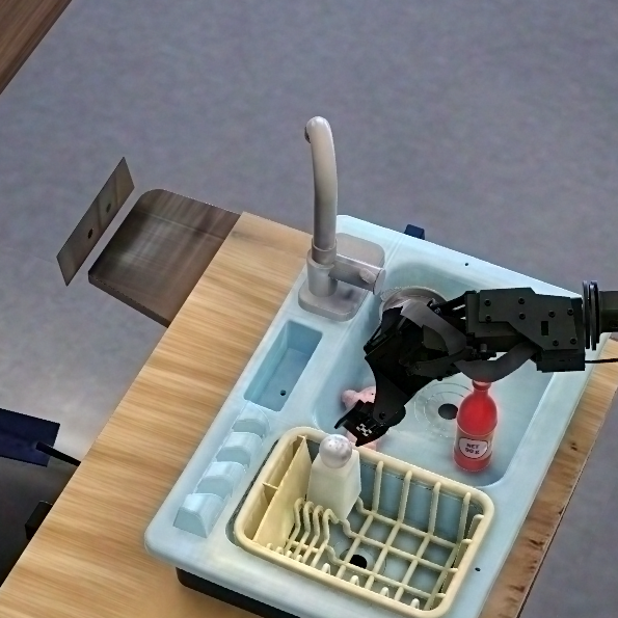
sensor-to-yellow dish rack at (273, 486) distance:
1.7 m.
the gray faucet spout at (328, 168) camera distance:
1.7 m.
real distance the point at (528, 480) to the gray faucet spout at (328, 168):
0.3 m.
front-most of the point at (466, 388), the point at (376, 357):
The point at (376, 357).
